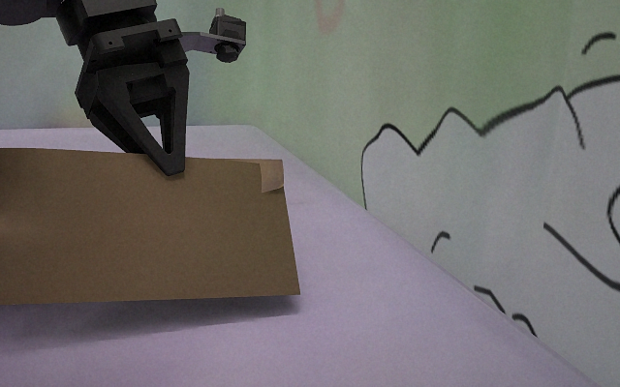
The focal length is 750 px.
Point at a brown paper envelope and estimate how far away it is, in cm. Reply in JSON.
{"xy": [230, 232], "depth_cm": 55.5}
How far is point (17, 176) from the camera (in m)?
0.504
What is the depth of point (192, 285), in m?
0.527
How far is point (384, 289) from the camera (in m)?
0.615
